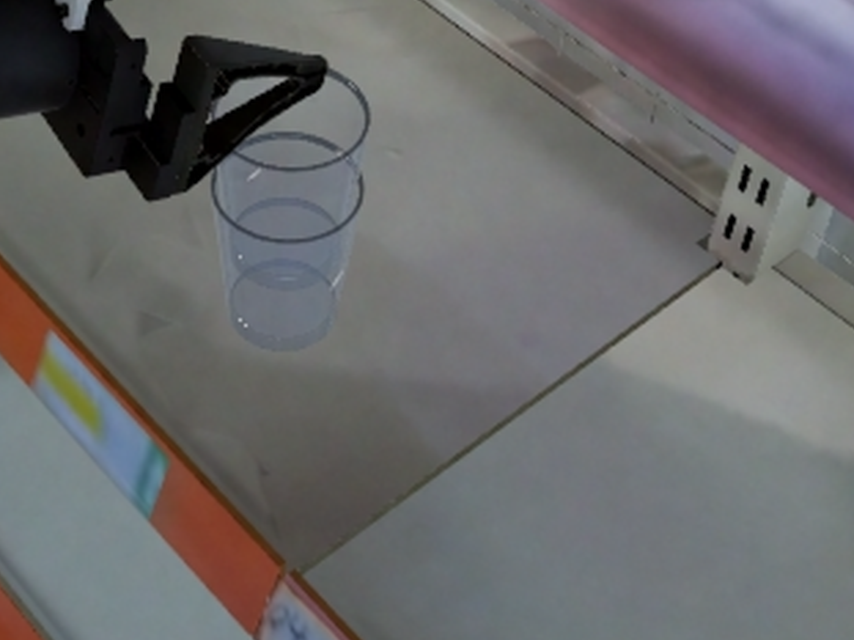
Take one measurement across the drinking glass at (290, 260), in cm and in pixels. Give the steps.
Real size ~ 5.7 cm
Endpoints: (219, 258), (348, 263)
Apparent size = sqrt((348 - 219)**2 + (263 - 258)**2) = 129 px
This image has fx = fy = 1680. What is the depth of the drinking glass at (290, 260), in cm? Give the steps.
Depth = focal length * real size / apparent size = 1680 * 5.7 / 129 = 74.2 cm
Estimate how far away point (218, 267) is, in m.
0.816
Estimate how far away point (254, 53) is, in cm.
62.4
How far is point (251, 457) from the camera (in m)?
0.736
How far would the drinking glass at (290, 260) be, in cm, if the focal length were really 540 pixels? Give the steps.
Depth = focal length * real size / apparent size = 540 * 5.7 / 129 = 23.9 cm
